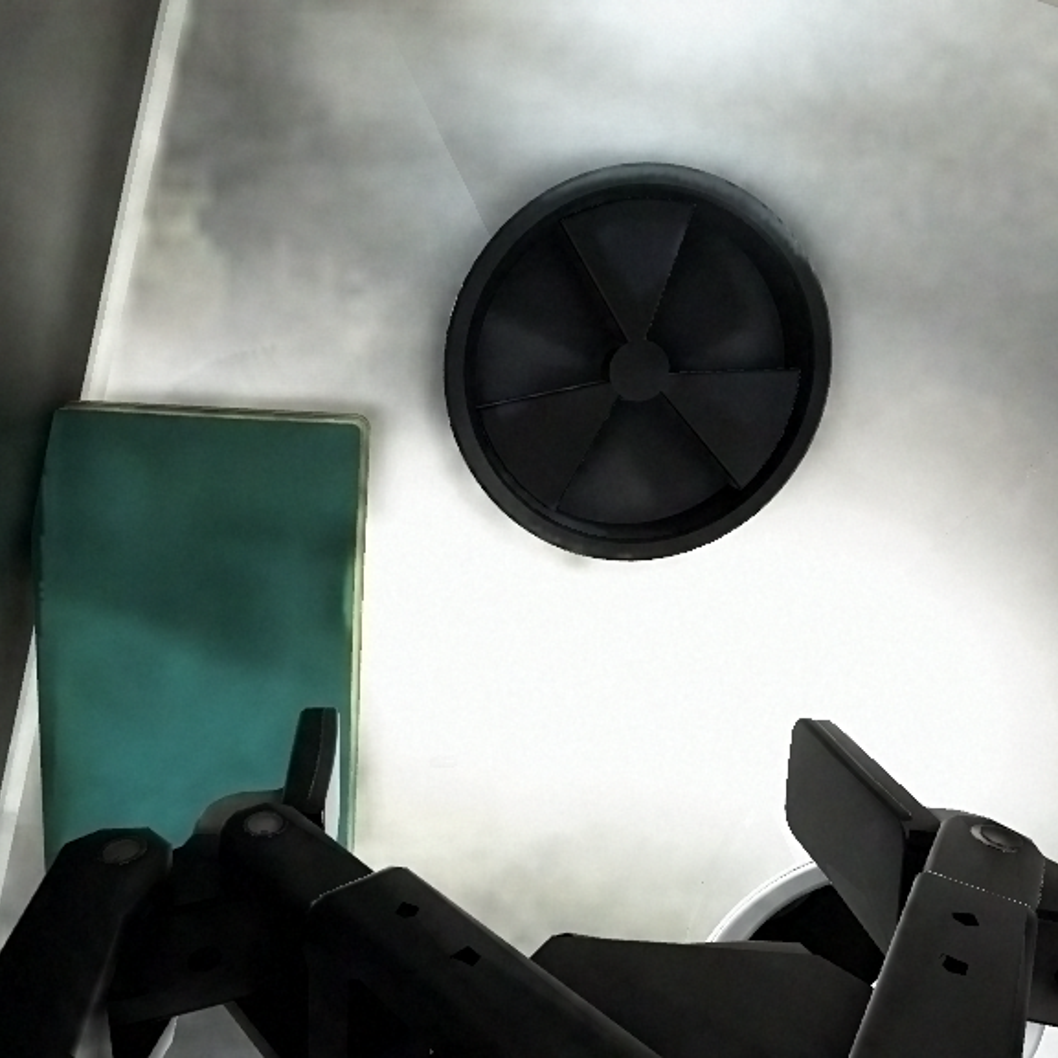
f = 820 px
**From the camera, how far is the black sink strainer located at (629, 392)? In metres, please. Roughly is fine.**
0.19

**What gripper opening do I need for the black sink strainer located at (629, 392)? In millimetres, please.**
90

